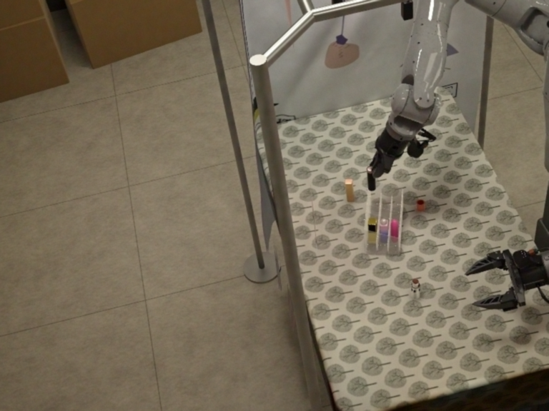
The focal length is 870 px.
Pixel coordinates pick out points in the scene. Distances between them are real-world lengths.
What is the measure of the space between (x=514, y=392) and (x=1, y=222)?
227.0 cm

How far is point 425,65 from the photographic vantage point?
1975mm

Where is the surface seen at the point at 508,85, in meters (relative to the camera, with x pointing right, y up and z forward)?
(0.999, 0.514, 3.714)

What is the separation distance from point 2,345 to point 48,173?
85.6 cm

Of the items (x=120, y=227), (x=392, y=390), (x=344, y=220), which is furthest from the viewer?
(x=120, y=227)

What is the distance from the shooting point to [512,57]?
383.1 centimetres

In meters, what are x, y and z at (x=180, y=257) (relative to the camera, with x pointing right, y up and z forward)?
(-0.355, -0.196, 3.293)

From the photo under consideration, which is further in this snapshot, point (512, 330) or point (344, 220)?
point (344, 220)

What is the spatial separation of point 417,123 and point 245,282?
1290mm

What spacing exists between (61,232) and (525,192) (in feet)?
5.93

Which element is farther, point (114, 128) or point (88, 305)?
point (114, 128)

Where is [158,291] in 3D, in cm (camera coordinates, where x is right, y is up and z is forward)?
(-42.6, -31.6, 319.6)

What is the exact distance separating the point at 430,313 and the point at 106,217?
173.5cm

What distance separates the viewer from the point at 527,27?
6.903 ft

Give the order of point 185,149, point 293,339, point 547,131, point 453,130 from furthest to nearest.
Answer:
point 185,149 > point 293,339 > point 453,130 > point 547,131

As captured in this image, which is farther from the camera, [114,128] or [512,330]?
[114,128]

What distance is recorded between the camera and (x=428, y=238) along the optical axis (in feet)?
7.44

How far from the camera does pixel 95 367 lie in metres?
3.01

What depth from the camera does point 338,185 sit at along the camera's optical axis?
7.972ft

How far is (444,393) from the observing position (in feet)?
6.43

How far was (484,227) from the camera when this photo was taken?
7.442 feet

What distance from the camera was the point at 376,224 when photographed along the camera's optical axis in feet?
7.29

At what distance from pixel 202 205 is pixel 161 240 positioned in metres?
0.22
